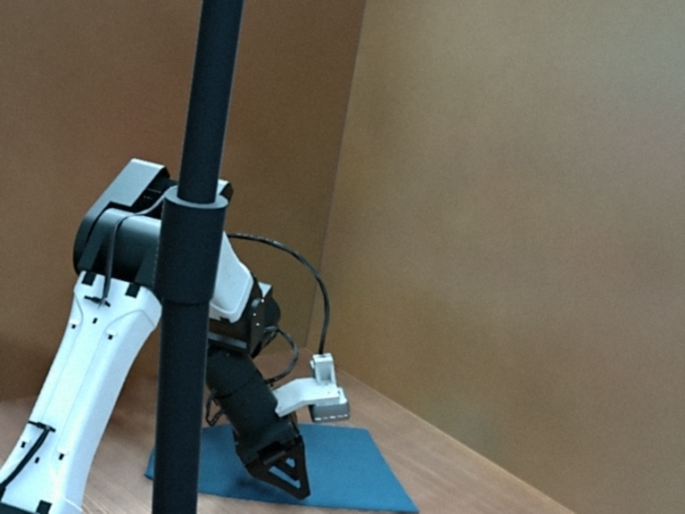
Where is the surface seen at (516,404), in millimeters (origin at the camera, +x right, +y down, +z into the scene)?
(215, 182, 1573)

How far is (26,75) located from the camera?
141.0cm

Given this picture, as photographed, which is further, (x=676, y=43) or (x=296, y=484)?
(x=296, y=484)

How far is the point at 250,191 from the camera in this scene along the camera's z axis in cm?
168.5

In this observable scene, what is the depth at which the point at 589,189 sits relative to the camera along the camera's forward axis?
57.60 inches

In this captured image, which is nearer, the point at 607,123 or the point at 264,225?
the point at 607,123

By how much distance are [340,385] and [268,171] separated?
12.26 inches

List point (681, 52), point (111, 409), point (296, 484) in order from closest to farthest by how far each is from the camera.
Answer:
point (111, 409)
point (681, 52)
point (296, 484)

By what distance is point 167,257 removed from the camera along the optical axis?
0.629 meters

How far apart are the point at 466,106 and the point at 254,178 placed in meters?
0.297

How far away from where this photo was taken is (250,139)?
5.429ft

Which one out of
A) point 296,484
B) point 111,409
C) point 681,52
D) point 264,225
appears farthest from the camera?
point 264,225

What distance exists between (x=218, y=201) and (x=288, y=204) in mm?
1107

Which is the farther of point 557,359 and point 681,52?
point 557,359

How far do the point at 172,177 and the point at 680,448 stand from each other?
2.261ft

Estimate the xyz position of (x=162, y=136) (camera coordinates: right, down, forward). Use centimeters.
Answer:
(-22.0, -14.8, 156.1)

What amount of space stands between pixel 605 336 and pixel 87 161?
25.08 inches

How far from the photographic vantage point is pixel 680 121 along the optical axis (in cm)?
136.5

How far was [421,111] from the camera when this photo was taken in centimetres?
164.9

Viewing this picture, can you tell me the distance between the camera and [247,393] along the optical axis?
1.336 m

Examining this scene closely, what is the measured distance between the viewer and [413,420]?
5.535ft

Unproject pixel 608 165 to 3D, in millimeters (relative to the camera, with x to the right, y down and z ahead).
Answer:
(301, -103, 1440)

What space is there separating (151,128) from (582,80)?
20.35 inches
